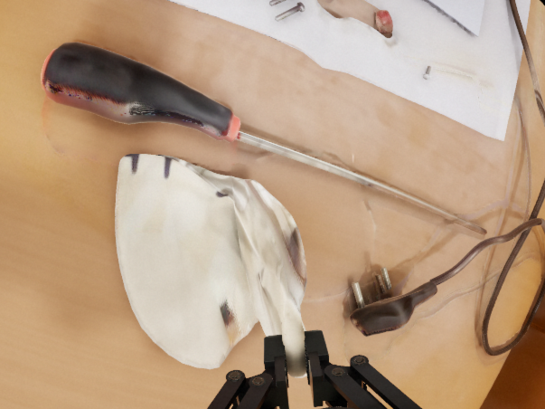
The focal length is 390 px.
### At what distance from the camera does the long screwdriver @ (84, 73) appear?
The photo places the long screwdriver @ (84, 73) at a depth of 176mm.

### Compute the depth of the dark brown power cord @ (376, 324) in camera coordinates.
The dark brown power cord @ (376, 324) sits 251mm from the camera.

### Estimate depth: the point at (52, 235).
Looking through the camera, the point at (52, 235) is about 215mm away.

